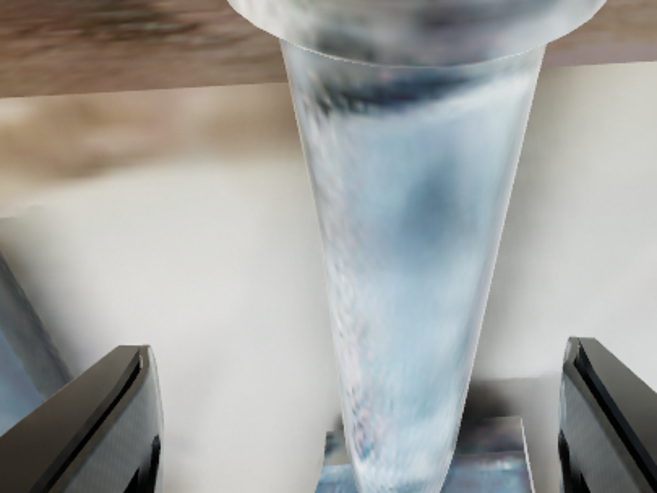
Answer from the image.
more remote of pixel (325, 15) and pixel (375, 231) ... pixel (375, 231)
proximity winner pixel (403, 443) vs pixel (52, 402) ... pixel (52, 402)
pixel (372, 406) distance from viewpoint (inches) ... 6
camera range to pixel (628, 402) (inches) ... 4
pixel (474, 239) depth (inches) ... 5
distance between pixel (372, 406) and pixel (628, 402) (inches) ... 2
